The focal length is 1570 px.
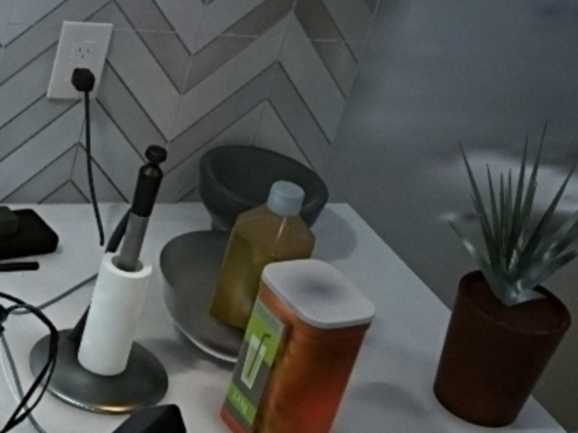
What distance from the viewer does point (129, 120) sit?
2346 mm

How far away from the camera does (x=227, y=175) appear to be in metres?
2.43

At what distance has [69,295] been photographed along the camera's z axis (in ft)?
7.07

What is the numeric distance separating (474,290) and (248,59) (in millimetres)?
519

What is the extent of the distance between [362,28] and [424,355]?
0.53 m

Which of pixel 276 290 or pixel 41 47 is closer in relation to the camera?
pixel 276 290

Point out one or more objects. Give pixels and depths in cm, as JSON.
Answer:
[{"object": "orange canister", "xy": [293, 343], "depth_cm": 187.2}, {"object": "paper towel holder", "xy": [97, 376], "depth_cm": 197.7}, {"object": "potted plant", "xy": [488, 327], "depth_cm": 207.4}, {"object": "black power strip", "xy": [22, 238], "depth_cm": 219.3}]

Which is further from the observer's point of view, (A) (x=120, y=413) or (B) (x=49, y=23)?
(B) (x=49, y=23)

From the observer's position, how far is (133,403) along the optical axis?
1.96 meters

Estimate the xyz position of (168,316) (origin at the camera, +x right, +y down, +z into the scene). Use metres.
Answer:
(-0.167, 0.139, 2.179)

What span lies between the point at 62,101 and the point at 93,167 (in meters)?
0.13

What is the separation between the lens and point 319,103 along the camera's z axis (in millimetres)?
2498

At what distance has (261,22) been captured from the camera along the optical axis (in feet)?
7.75

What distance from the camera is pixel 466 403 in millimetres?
2139

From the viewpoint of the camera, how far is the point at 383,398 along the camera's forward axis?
2149 mm

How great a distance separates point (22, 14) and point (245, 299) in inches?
19.96

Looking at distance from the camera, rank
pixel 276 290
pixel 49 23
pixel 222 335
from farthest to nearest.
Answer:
pixel 49 23
pixel 222 335
pixel 276 290

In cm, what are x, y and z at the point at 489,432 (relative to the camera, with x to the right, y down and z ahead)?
(27.4, 29.5, 214.8)
